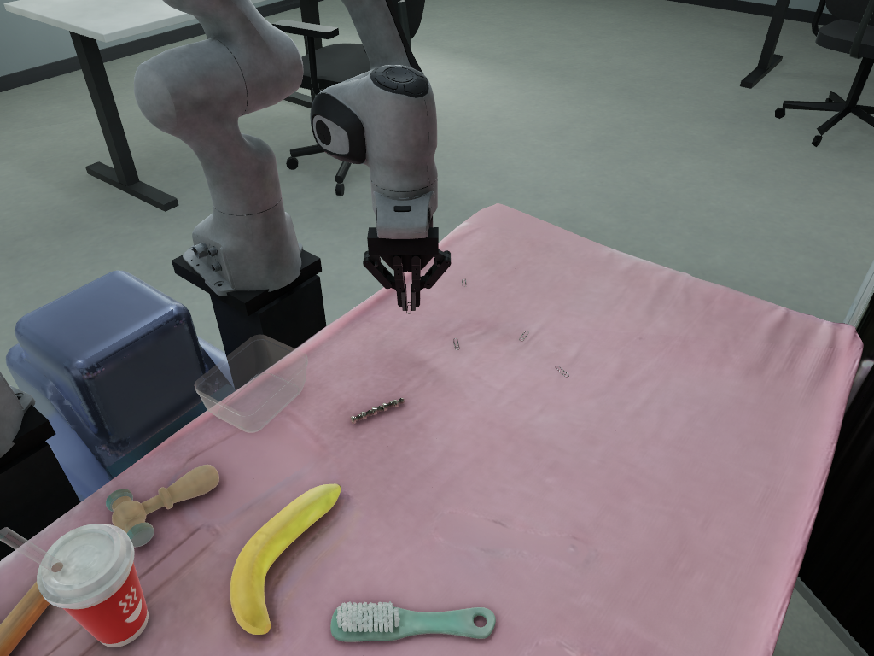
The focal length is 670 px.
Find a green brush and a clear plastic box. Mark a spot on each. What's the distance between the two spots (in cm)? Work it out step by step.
Green brush: at (382, 616), depth ≈ 69.8 cm
Clear plastic box: at (265, 386), depth ≈ 97.5 cm
Difference across the image ≈ 29.1 cm
Depth difference = 97.5 − 69.8 = 27.7 cm
Straight-line distance = √(difference across the image² + depth difference²) = √(29.1² + 27.7²) = 40.2 cm
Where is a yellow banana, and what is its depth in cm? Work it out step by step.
Position in the image: (280, 530)
Edges: (238, 623), (306, 491)
Size in the image = √((306 − 238)² + (623 − 491)²) = 148 px
Physical size ≈ 16.0 cm
Depth = focal length × physical size ÷ size in the image = 670 × 16.0 ÷ 148 = 72.4 cm
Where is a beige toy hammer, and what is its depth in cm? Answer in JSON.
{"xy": [130, 509], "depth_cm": 76.9}
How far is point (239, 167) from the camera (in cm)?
99.3
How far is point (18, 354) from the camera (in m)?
1.10
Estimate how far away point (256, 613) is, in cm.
68.3
